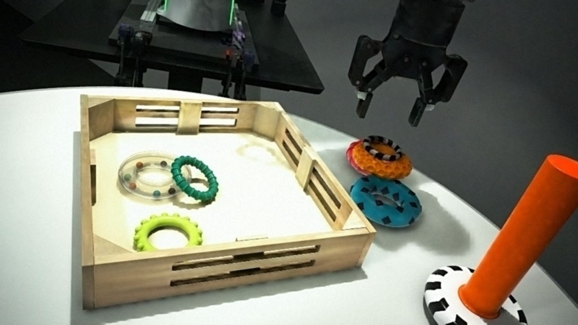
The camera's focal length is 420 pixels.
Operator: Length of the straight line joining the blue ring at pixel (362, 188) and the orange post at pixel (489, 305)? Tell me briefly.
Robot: 8.1 inches
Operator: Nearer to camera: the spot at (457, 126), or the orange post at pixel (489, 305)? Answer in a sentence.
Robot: The orange post at pixel (489, 305) is closer to the camera.
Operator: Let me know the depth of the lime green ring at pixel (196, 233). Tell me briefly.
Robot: 17.0 inches or so.
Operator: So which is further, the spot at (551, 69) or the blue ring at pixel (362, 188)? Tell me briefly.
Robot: Probably the spot at (551, 69).
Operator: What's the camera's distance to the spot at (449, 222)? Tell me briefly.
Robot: The depth is 23.1 inches.
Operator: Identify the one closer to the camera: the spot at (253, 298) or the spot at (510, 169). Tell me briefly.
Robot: It looks like the spot at (253, 298) is nearer.
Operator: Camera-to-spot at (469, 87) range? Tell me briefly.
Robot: Maybe 64.0 inches.
